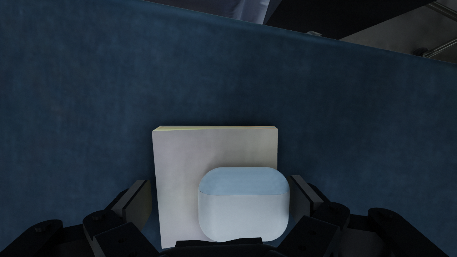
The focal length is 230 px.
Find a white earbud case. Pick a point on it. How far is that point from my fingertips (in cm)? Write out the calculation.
Where the fingertips would meet: pixel (219, 188), depth ≈ 14.9 cm
White earbud case: pixel (231, 203), depth ≈ 12.5 cm
Forward = object depth − fingertip depth = 12.5 − 14.9 = -2.4 cm
Right of the fingertips ≈ 0.7 cm
Down from the fingertips ≈ 0.2 cm
Distance = √(forward² + right² + down²) = √((-2.4)² + 0.7² + 0.2²) = 2.5 cm
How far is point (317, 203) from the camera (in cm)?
10.7
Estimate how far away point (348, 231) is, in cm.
9.4
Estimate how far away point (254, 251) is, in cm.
7.5
